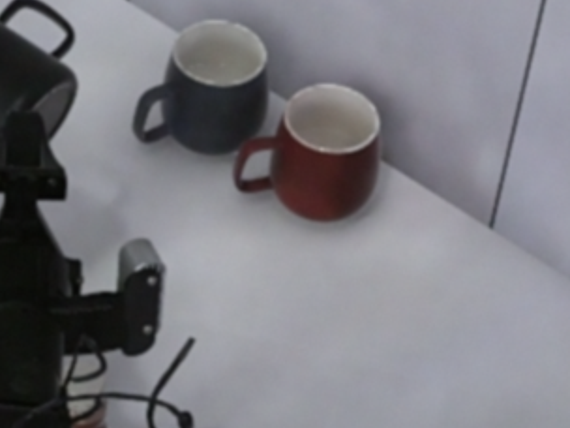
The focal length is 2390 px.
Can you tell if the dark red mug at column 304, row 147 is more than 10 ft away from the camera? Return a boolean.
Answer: False
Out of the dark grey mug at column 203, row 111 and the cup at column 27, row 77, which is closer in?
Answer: cup
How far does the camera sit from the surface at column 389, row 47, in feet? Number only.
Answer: 6
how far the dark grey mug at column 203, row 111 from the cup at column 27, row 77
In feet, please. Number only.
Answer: 1
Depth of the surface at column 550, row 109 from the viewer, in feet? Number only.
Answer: 6
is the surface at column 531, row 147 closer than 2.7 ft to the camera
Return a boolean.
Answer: False
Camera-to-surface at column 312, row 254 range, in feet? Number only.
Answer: 6
